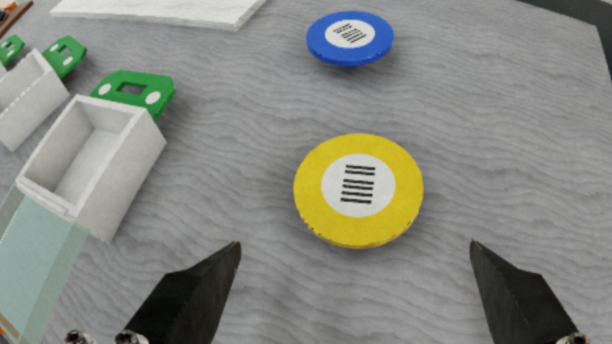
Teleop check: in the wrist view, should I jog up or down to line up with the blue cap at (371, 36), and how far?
7.3 cm up.
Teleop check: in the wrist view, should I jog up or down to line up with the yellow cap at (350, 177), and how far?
0.8 cm up.
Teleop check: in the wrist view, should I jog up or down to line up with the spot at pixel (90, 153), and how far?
0.6 cm up.
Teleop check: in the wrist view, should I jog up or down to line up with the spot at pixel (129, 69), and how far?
5.7 cm up.
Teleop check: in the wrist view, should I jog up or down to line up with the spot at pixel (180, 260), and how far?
3.4 cm down.
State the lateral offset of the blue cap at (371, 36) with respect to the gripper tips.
1.0 cm to the right.
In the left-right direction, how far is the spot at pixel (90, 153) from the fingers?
18.6 cm to the left.
